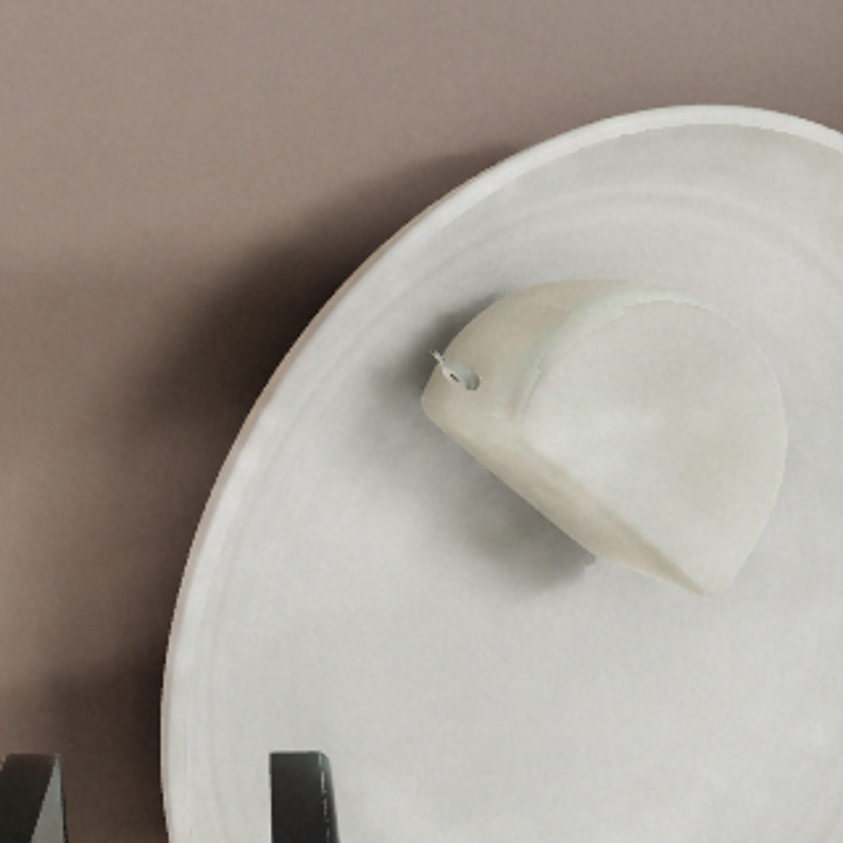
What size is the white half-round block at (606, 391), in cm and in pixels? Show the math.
Real size ≈ 6.1 cm
Edges: (495, 300), (766, 522)
Size in the image = √((766 - 495)² + (522 - 300)²) = 350 px
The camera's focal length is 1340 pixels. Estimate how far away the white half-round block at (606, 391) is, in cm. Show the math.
Depth = focal length · real size / size in the image = 1340 · 6.1 / 350 = 23.4 cm
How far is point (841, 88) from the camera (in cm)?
26.6
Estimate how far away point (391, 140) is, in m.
0.228
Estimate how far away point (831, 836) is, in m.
0.302
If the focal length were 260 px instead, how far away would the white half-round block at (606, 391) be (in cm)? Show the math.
Depth = focal length · real size / size in the image = 260 · 6.1 / 350 = 4.5 cm
